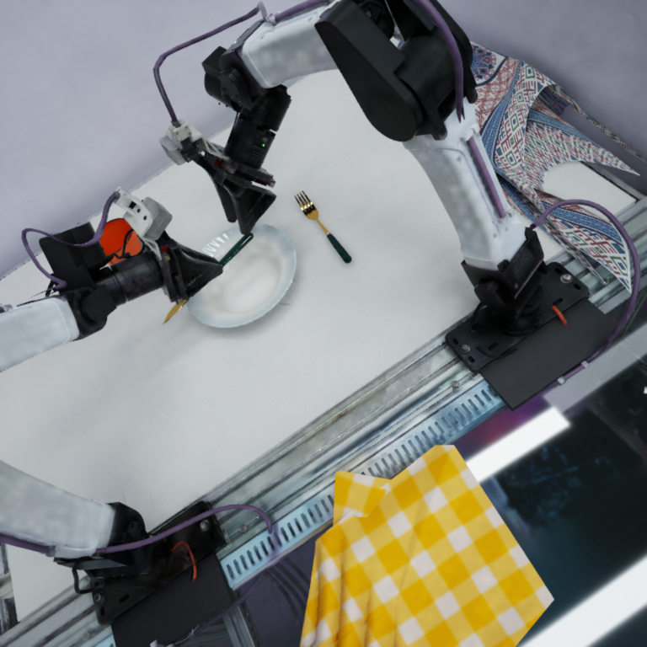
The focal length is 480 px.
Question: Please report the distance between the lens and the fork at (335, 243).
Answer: 84.2 cm

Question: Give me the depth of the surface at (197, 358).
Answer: 82.8 cm

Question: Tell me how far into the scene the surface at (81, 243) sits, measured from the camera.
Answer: 63.0 cm

